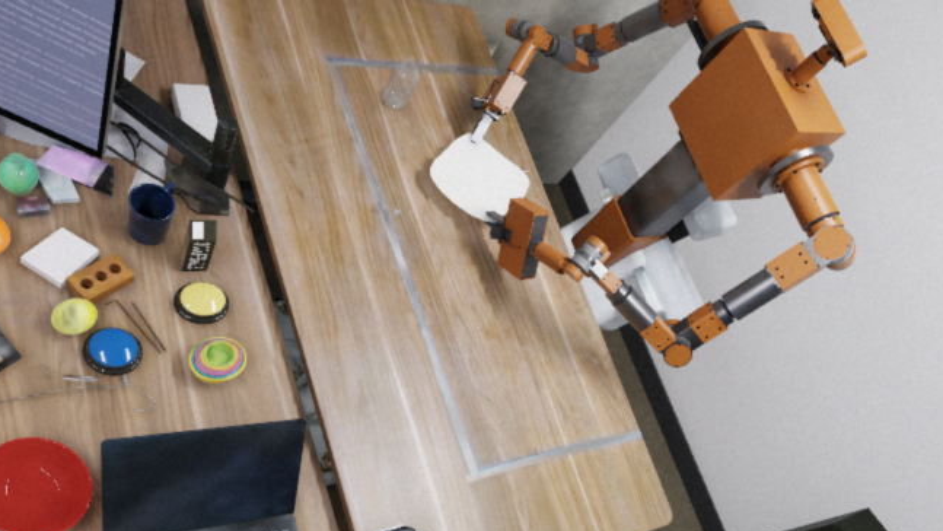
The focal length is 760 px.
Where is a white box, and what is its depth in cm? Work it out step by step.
Location: (63, 263)
Edge pixels: (39, 274), (79, 237)
Span in the image = sqrt((79 - 39)**2 + (274 - 237)**2) = 54 px
True span ~ 9.7 cm
Depth = focal length * true span / span in the image = 760 * 9.7 / 54 = 136.5 cm
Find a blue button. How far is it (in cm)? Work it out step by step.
Location: (104, 347)
Edge pixels: (112, 328), (112, 376)
Span in the image = 376 - 328 = 48 px
True span ~ 8.4 cm
Depth = focal length * true span / span in the image = 760 * 8.4 / 48 = 133.0 cm
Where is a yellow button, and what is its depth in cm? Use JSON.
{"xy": [214, 307], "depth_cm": 144.7}
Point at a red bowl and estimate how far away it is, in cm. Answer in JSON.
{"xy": [40, 501], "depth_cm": 120.9}
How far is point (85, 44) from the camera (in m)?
1.190
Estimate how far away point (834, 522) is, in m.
2.248
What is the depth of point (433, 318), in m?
1.646
